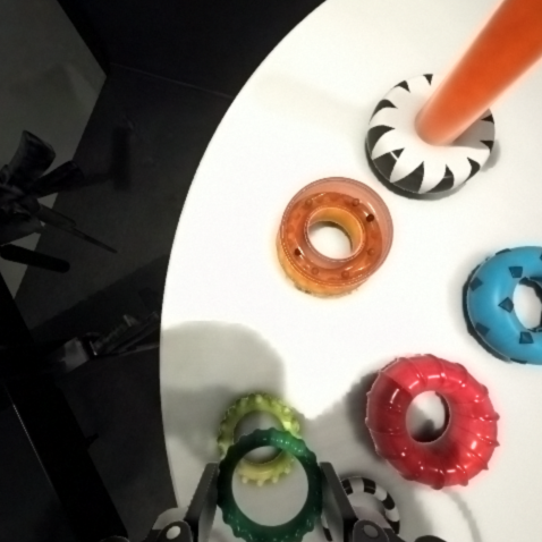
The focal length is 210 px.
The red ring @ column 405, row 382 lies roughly 113 millimeters from the fingertips.
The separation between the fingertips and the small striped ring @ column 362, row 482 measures 94 millimeters.
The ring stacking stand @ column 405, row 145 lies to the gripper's right.
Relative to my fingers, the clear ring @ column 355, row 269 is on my right.
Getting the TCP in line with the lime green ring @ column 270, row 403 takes 2 millimeters to the right and 25 millimeters up.
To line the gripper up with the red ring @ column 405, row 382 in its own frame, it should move 100 millimeters to the right and 44 millimeters up.
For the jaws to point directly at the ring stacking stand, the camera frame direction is up.
